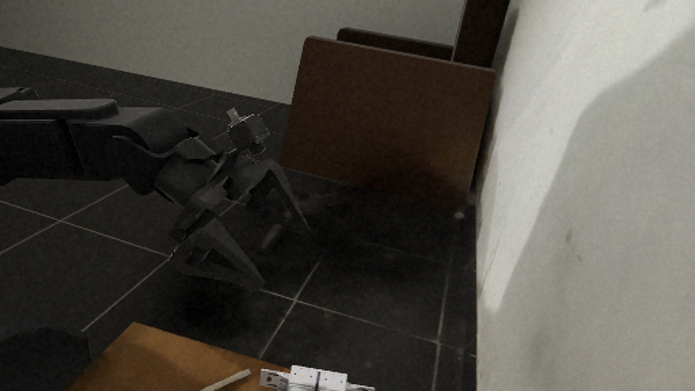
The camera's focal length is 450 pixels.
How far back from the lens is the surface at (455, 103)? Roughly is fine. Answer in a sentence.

The range from the camera to the surface at (455, 103) is 186 cm.

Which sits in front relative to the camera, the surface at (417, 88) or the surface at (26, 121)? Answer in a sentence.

Of the surface at (417, 88) and the surface at (26, 121), the shallower in depth is the surface at (26, 121).

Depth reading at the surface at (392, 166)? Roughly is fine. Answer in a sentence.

The surface at (392, 166) lies at roughly 191 cm from the camera.

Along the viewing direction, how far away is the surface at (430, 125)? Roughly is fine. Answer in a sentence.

From where the picture was taken, the surface at (430, 125) is about 188 cm away.

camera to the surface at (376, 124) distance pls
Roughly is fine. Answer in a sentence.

Judging by eye, the surface at (376, 124) is 191 cm from the camera.

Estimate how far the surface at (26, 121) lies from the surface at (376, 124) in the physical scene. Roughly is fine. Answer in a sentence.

The 3D distance between the surface at (376, 124) and the surface at (26, 121) comes to 154 cm.

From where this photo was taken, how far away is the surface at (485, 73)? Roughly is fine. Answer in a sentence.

The estimated depth of the surface at (485, 73) from the camera is 184 cm.

